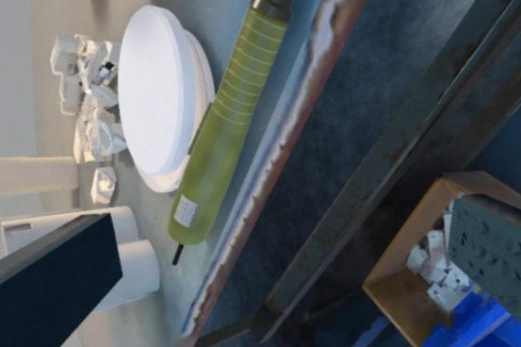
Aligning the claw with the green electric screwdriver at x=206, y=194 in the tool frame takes 6 centimetres left and 4 centimetres down.
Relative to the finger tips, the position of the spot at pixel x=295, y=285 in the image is lower.
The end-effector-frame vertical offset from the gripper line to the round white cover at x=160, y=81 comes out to 6 centimetres up.
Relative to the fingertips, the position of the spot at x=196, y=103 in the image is higher.
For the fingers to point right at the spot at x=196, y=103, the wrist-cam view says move up.
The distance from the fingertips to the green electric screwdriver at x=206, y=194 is 21 centimetres.
